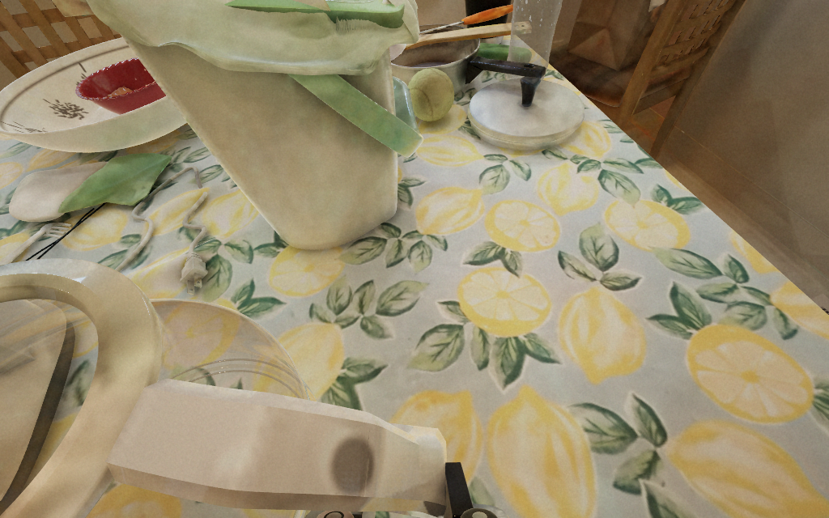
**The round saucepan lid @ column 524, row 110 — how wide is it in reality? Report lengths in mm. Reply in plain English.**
The breadth of the round saucepan lid @ column 524, row 110 is about 95 mm.

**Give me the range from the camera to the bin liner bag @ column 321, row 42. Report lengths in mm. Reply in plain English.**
The camera is separated from the bin liner bag @ column 321, row 42 by 193 mm.

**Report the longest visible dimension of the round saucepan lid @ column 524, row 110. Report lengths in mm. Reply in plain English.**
A ruler laid along the round saucepan lid @ column 524, row 110 would read about 150 mm.

